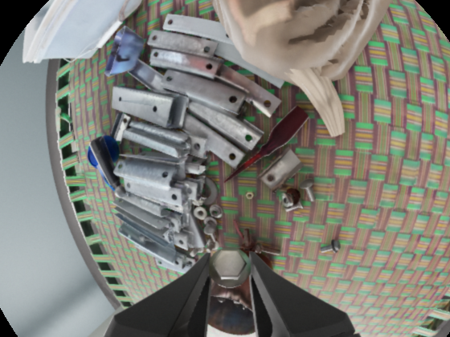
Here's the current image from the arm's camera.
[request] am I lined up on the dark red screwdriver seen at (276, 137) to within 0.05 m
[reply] no
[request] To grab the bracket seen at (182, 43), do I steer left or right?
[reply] left
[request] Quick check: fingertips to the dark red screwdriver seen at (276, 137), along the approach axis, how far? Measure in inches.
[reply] 6.2
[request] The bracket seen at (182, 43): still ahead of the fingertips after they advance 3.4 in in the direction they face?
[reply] yes
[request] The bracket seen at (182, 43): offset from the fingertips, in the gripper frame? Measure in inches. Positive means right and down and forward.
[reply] (-3.1, -9.1, 7.8)
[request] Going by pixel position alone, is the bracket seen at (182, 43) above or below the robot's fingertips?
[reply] above
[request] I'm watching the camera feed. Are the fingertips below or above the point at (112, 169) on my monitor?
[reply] below
